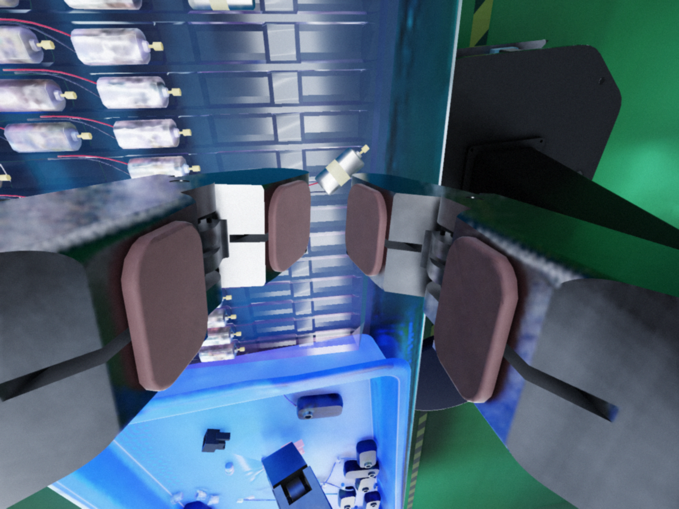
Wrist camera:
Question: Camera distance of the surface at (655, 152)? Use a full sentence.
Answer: Relative to the camera, the surface at (655, 152) sits at a depth of 112.6 centimeters.

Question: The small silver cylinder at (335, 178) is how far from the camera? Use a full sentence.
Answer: The distance from the camera to the small silver cylinder at (335, 178) is 16.2 centimeters.

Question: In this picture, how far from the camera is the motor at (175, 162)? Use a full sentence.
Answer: Judging by eye, the motor at (175, 162) is 15.4 centimeters from the camera.

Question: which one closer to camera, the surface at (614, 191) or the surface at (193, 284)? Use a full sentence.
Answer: Between the surface at (614, 191) and the surface at (193, 284), the one closer to the camera is the surface at (193, 284).

